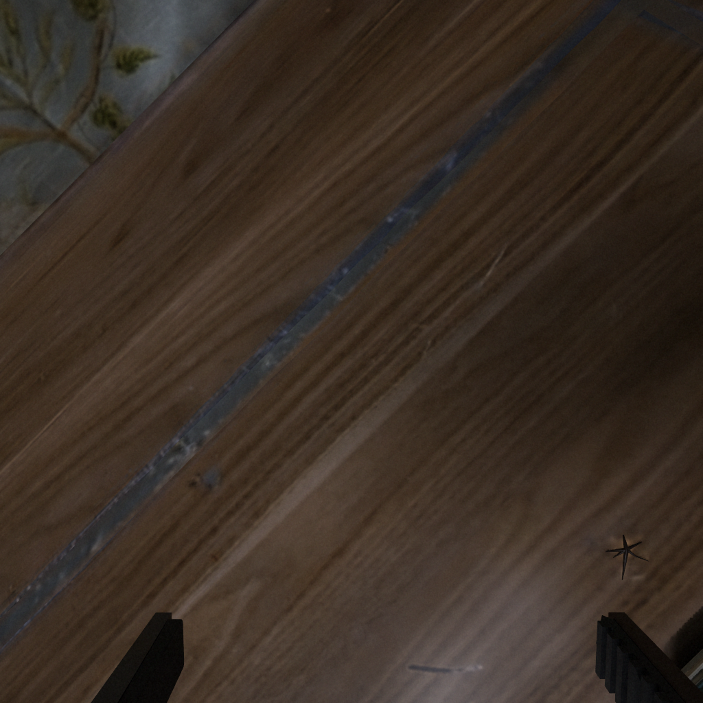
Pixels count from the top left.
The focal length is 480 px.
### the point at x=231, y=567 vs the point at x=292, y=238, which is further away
point at x=292, y=238

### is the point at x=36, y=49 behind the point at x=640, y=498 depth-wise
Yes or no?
Yes

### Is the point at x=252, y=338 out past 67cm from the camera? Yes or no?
No

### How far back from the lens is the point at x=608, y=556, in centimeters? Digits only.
24.2

